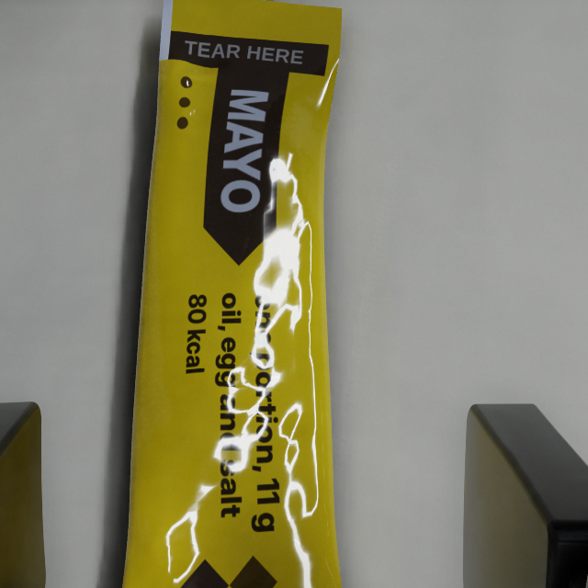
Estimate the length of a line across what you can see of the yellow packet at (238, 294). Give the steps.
Physical size ≈ 2.7 cm
Opposite edges: (141, 294), (326, 294)
Size in pixels = 326 - 141 = 185 px
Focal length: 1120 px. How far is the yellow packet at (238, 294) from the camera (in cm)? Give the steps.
Distance from the camera = focal length × physical size / size in pixels = 1120 × 2.7 / 185 = 16.3 cm
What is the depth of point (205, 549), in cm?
14.7
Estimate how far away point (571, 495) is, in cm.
8.8
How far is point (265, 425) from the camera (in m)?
0.153
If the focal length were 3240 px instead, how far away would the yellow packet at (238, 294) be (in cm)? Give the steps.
Distance from the camera = focal length × physical size / size in pixels = 3240 × 2.7 / 185 = 47.3 cm
